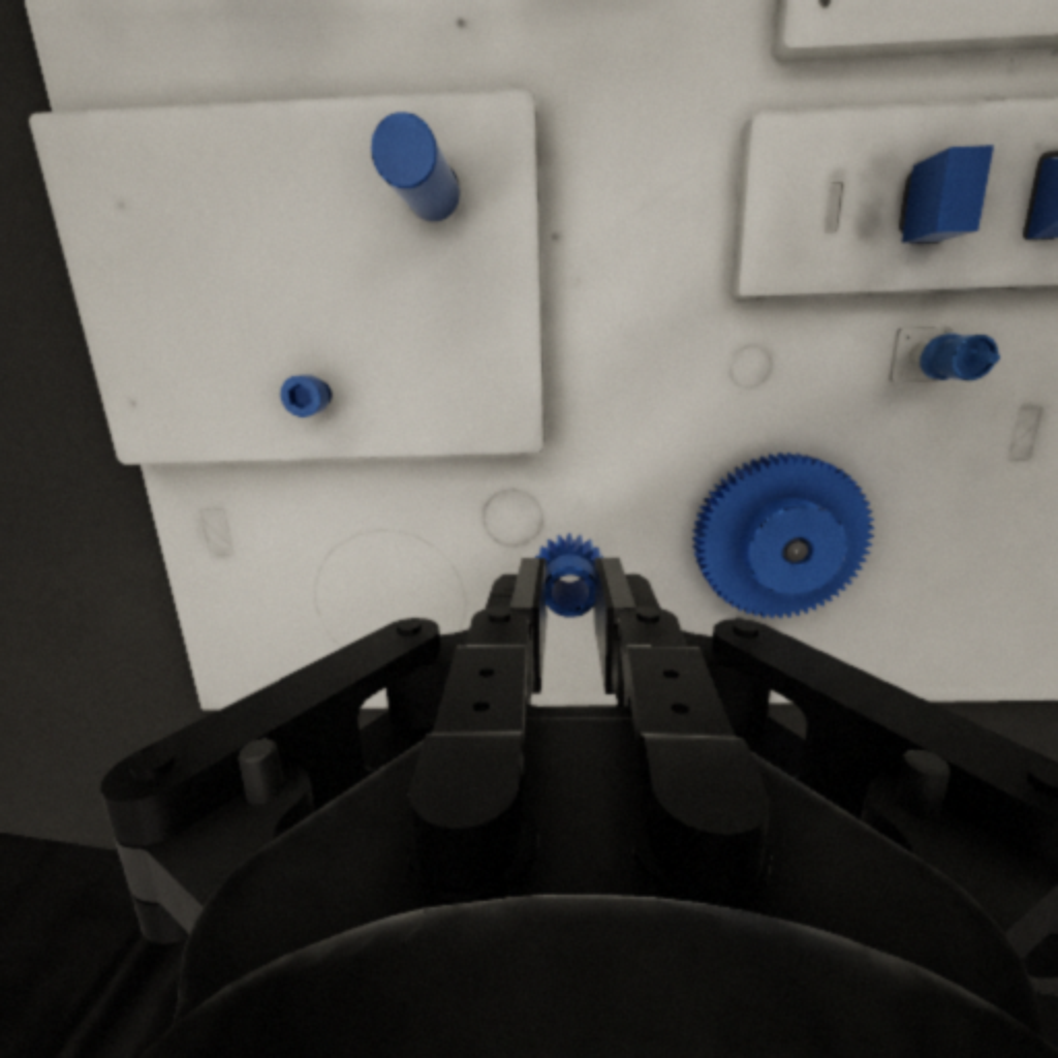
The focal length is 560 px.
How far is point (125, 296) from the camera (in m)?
0.181
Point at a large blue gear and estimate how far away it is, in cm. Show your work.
Pixel: (763, 517)
Endpoints: (720, 597), (844, 472)
Span in pixels = sqrt((844 - 720)**2 + (597 - 472)**2) = 176 px
True span ~ 6.2 cm
Distance from the camera = focal length * true span / span in pixels = 560 * 6.2 / 176 = 19.7 cm
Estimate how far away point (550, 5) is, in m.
0.165
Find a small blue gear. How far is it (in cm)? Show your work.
Pixel: (563, 600)
Endpoints: (565, 539), (581, 615)
Span in pixels = sqrt((581 - 565)**2 + (615 - 539)**2) = 78 px
True span ~ 2.3 cm
Distance from the camera = focal length * true span / span in pixels = 560 * 2.3 / 78 = 16.5 cm
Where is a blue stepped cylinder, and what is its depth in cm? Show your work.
Pixel: (947, 348)
Endpoints: (959, 334), (959, 379)
Span in pixels = 379 - 334 = 45 px
True span ~ 1.3 cm
Distance from the camera = focal length * true span / span in pixels = 560 * 1.3 / 45 = 16.2 cm
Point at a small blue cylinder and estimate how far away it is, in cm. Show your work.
Pixel: (313, 401)
Endpoints: (281, 395), (332, 395)
Span in pixels = 332 - 281 = 51 px
True span ~ 1.5 cm
Distance from the camera = focal length * true span / span in pixels = 560 * 1.5 / 51 = 16.5 cm
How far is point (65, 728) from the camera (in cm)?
25.9
